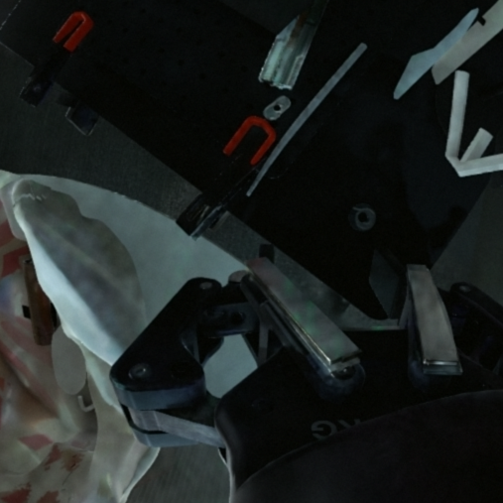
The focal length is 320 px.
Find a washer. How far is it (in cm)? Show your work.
Pixel: (359, 208)
Edge pixels: (362, 203), (362, 231)
Span in the image = 231 - 203 = 28 px
Physical span ≈ 2.4 cm
Depth = focal length * physical span / span in the image = 320 * 2.4 / 28 = 27.4 cm
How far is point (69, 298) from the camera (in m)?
0.125
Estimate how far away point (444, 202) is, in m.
0.269
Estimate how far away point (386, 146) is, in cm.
26.5
